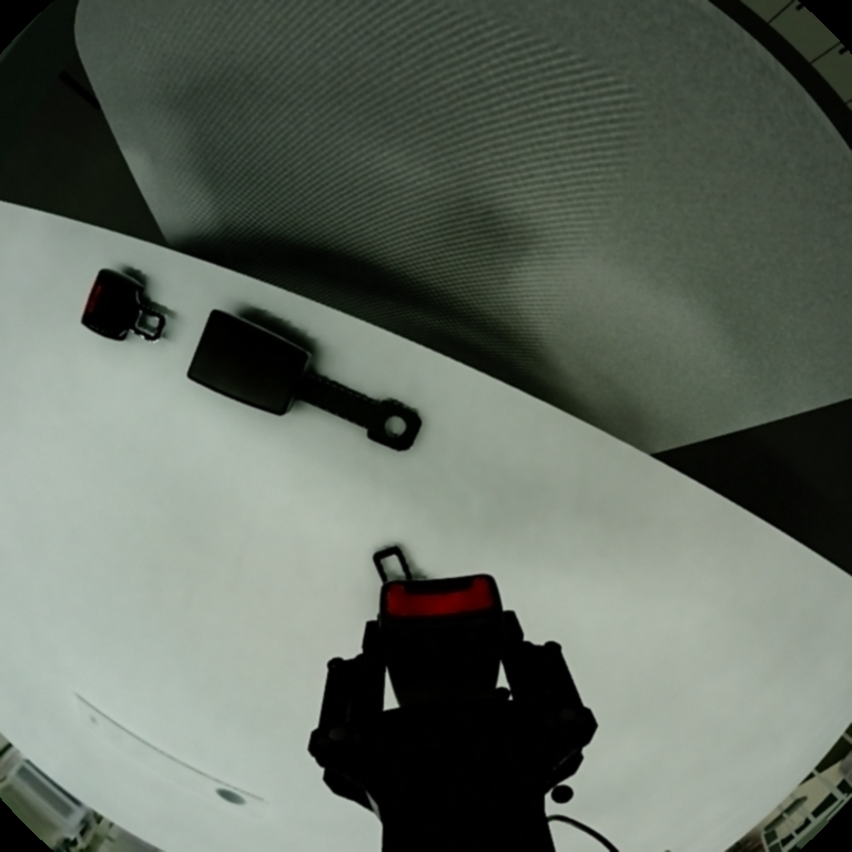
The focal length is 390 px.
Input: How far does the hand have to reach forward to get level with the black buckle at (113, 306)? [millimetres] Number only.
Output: 100
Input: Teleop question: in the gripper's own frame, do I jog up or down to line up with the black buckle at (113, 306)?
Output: up
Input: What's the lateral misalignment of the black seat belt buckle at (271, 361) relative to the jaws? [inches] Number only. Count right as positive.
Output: -3.9
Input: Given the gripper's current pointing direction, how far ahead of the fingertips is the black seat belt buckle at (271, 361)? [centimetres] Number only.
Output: 9.3
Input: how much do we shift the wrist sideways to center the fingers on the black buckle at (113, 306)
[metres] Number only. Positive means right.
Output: -0.237
